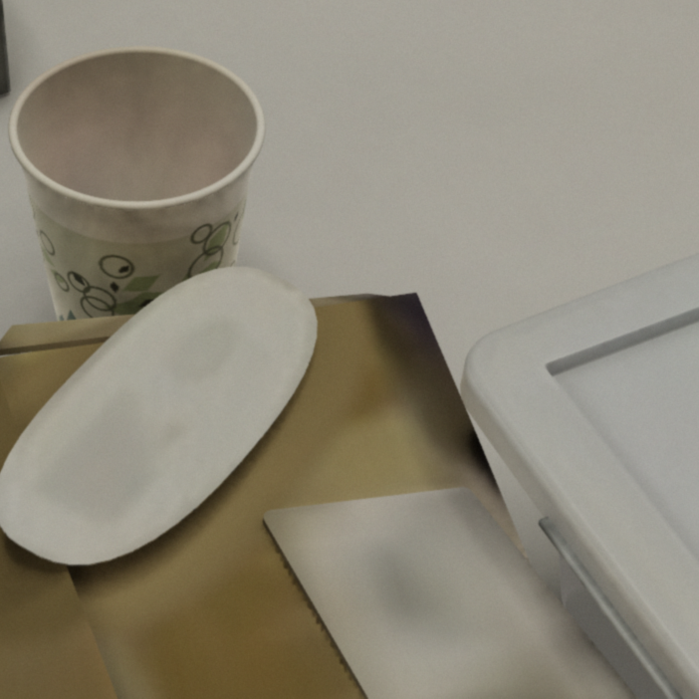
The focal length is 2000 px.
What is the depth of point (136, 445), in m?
0.60
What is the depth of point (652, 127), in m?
0.88
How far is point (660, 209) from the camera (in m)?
0.84
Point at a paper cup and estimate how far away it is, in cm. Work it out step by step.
Pixel: (184, 153)
Edges: (30, 205), (262, 142)
Apparent size = sqrt((262 - 30)^2 + (205 - 142)^2) = 240 px
Physical size ≈ 8.3 cm
Distance from the camera = focal length * physical size / apparent size = 2000 * 8.3 / 240 = 69.2 cm
